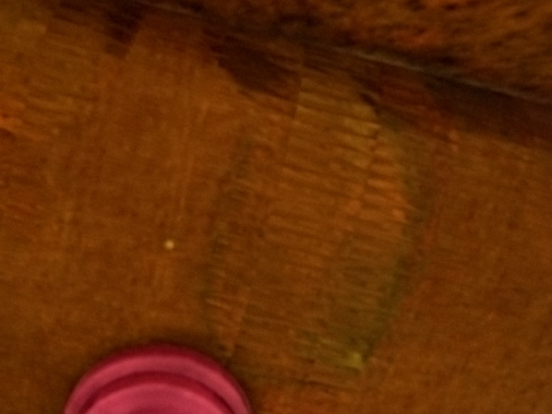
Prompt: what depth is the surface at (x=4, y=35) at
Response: That's 133 mm.

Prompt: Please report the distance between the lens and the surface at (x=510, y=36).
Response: 177 mm.

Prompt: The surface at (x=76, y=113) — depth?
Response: 141 mm from the camera.

